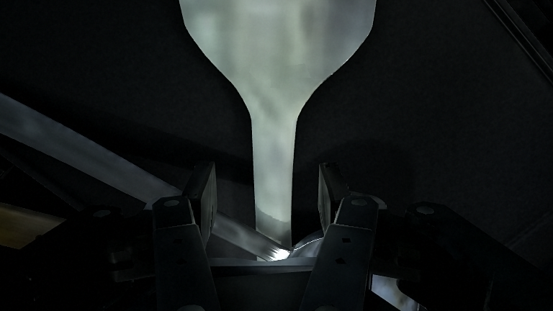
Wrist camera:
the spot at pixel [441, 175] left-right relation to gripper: right
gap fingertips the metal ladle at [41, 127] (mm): 122
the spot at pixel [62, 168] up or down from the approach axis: down
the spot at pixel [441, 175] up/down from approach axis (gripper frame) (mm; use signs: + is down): 21
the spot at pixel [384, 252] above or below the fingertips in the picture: below
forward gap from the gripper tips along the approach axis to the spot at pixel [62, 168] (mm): 54
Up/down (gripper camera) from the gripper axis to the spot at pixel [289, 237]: down
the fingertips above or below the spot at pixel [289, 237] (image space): above
